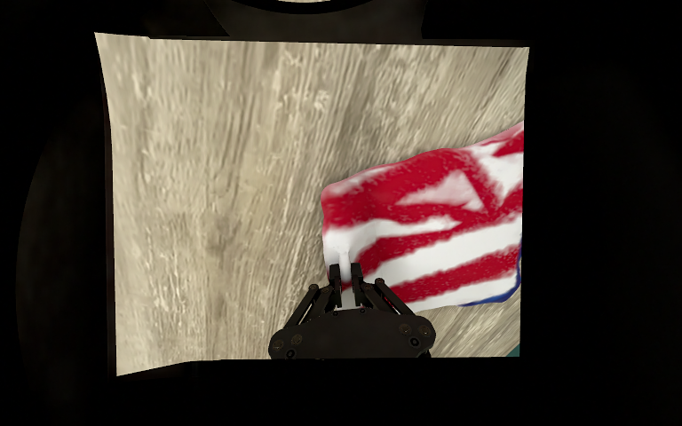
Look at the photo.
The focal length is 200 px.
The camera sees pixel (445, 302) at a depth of 25.6 cm.
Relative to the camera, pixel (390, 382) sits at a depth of 1.8 cm.
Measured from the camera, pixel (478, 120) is 17.1 cm away.
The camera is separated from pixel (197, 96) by 15.3 cm.
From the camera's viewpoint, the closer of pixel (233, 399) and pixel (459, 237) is pixel (233, 399).
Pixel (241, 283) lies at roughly 23.6 cm from the camera.
